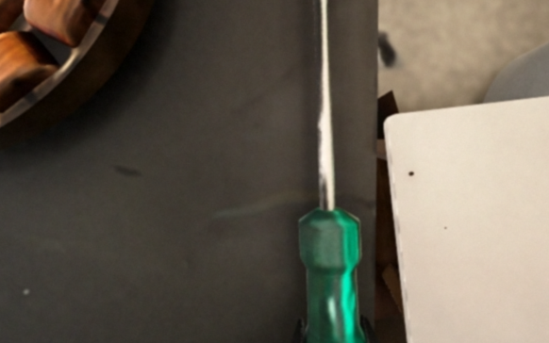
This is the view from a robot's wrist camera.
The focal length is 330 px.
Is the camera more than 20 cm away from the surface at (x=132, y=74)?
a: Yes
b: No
b
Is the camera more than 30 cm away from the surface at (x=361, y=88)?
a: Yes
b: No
b
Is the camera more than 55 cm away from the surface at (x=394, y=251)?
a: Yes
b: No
a
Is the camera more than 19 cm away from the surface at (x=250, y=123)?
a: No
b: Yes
a
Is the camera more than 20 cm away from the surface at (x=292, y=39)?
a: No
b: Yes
a
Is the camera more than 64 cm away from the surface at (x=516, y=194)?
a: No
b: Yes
a
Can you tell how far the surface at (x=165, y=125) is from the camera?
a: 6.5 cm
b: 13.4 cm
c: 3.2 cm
b
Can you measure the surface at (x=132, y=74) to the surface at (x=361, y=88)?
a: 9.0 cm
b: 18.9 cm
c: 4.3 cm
a
